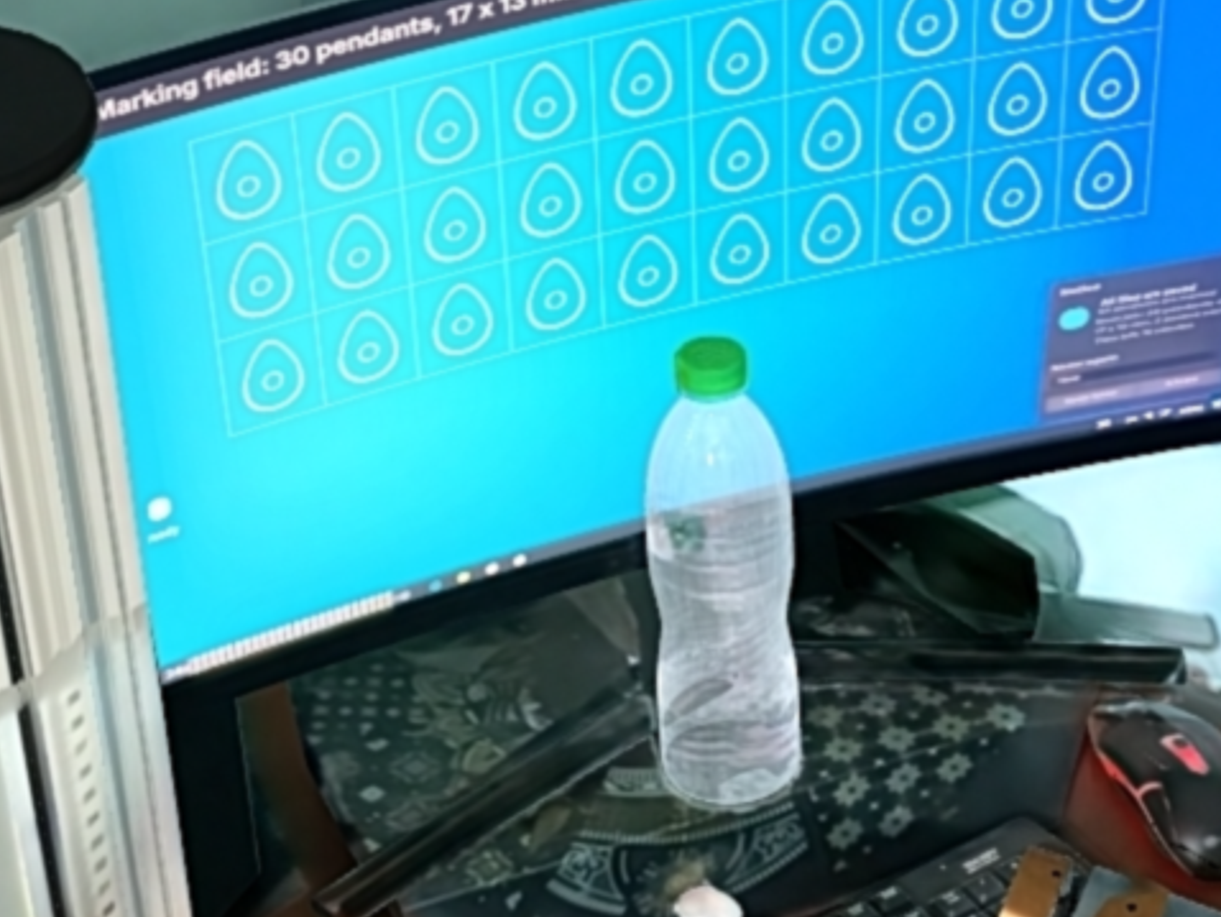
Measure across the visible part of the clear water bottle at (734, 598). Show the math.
Actual size ≈ 6.0 cm
Edges: (656, 602), (788, 596)
Size in pixels = √((788 - 656)² + (602 - 596)²) = 132 px
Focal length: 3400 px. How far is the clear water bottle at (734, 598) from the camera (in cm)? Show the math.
Distance from the camera = focal length · actual size / size in pixels = 3400 · 6.0 / 132 = 154.5 cm
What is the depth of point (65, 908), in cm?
111.8
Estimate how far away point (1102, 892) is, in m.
1.170
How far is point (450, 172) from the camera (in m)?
1.403
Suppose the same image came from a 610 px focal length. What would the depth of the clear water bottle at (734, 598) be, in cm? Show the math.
Distance from the camera = focal length · actual size / size in pixels = 610 · 6.0 / 132 = 27.7 cm
